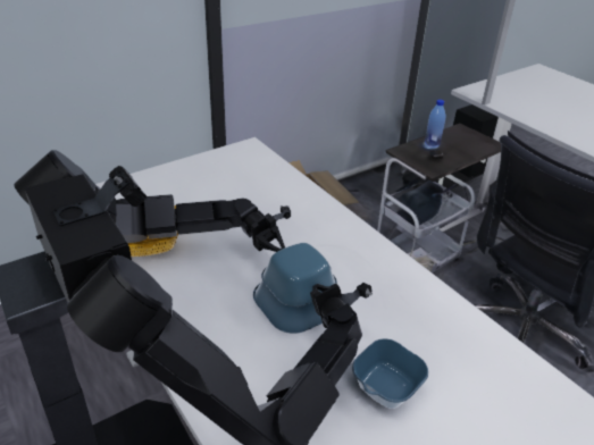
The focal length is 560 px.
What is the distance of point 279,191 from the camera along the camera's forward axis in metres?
1.954

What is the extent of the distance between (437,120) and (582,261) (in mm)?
831

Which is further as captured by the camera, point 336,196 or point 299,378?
point 336,196

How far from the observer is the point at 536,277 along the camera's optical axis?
216.5 centimetres

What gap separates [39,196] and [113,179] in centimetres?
14.6

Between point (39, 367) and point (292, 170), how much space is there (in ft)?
3.892

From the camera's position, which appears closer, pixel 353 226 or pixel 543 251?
pixel 353 226

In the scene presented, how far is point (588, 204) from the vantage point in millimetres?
1816

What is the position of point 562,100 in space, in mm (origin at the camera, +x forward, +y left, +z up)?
(2669, -1298, 597)

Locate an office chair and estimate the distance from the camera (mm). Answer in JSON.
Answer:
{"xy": [576, 223], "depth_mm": 1899}

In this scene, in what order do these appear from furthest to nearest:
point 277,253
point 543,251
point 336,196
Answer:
point 336,196, point 543,251, point 277,253

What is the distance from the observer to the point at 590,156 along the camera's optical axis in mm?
2246

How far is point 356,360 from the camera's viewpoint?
1299 mm

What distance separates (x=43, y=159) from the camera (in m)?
1.150

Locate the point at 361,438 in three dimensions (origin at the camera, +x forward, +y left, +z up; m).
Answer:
(1.215, -0.139, -0.459)

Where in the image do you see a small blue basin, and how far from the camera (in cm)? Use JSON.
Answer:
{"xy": [381, 379], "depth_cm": 133.4}

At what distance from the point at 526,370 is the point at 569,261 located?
0.758m

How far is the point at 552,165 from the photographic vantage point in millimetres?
1767

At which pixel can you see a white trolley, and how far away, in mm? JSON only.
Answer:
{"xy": [453, 145], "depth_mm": 2514}

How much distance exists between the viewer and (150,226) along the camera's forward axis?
150.6cm

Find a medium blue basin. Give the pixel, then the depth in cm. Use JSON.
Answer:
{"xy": [307, 266], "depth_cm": 142.6}

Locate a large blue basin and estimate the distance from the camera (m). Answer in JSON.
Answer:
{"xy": [307, 317], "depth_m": 1.442}
